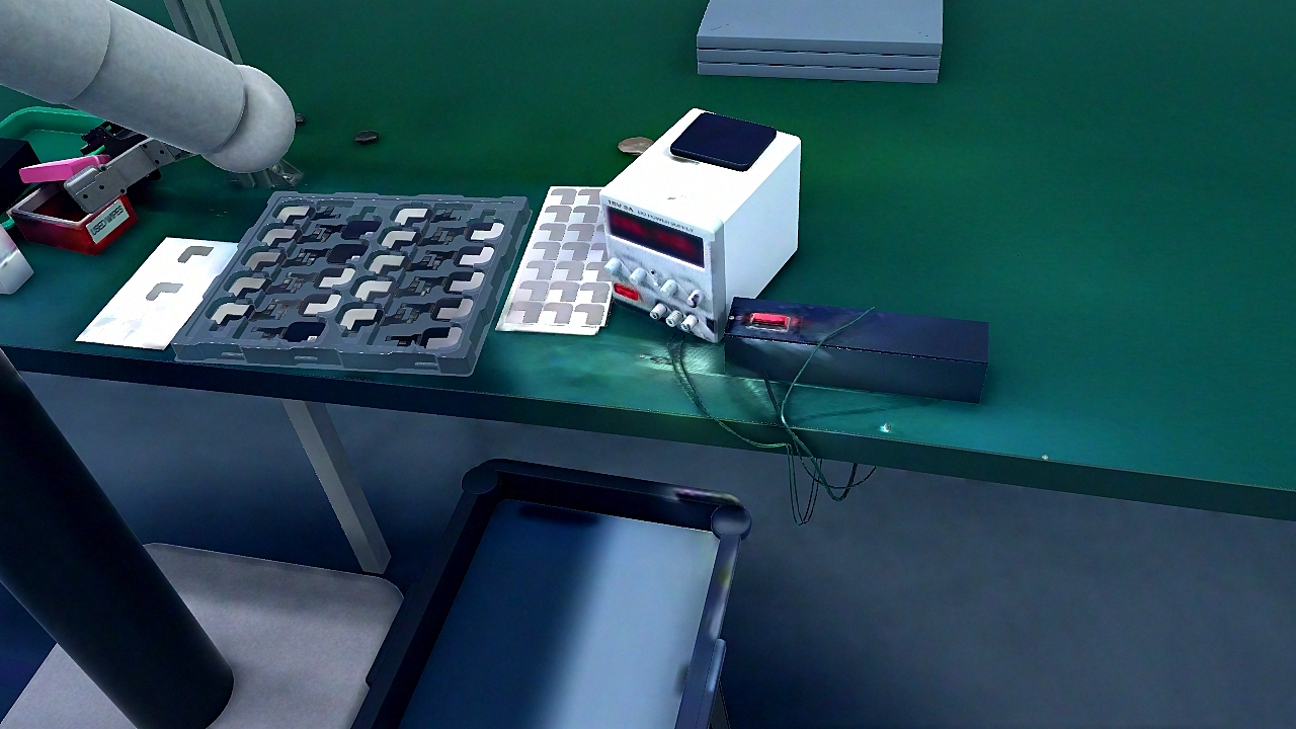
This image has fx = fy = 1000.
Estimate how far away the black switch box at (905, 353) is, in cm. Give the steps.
Physical span ~ 15.1 cm
Endpoints: (822, 344), (988, 363)
Span in pixels = sqrt((988 - 822)**2 + (363 - 344)**2) = 167 px
Distance from the camera = focal length * physical span / span in pixels = 1000 * 15.1 / 167 = 90.4 cm
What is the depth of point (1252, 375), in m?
0.962
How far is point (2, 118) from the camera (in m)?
1.513
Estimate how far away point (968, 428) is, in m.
0.941
